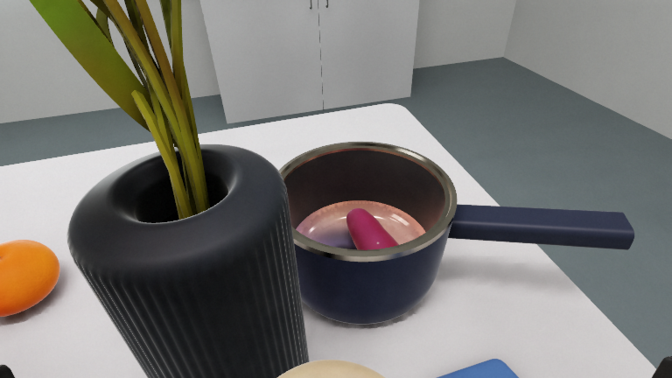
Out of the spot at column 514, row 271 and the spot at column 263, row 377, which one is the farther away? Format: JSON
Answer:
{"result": "spot at column 514, row 271"}
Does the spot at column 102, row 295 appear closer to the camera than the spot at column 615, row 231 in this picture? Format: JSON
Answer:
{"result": true}
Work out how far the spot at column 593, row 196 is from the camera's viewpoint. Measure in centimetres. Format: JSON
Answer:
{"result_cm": 165.4}
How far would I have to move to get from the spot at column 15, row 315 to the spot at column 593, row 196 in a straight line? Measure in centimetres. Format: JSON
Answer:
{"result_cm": 192.0}
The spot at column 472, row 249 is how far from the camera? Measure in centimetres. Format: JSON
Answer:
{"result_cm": 40.1}
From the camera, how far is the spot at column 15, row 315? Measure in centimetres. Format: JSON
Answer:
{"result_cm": 35.1}
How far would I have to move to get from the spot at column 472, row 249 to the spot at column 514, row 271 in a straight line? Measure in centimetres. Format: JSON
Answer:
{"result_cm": 4.5}
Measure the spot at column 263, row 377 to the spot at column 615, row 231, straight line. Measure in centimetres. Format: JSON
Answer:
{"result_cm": 27.3}
